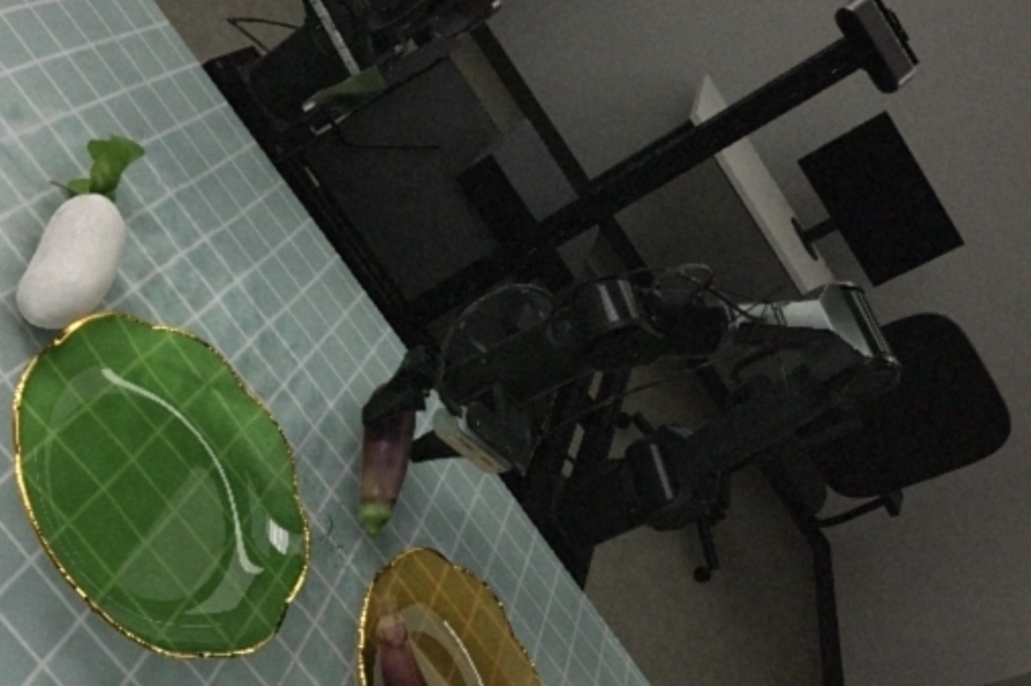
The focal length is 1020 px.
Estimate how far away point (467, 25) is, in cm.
124.3
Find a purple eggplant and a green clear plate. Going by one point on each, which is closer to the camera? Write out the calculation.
Purple eggplant: at (384, 455), depth ≈ 90.1 cm
Green clear plate: at (177, 571), depth ≈ 69.3 cm
Depths: 69.3 < 90.1
Closer: green clear plate
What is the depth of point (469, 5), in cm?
121.8
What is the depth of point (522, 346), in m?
0.851
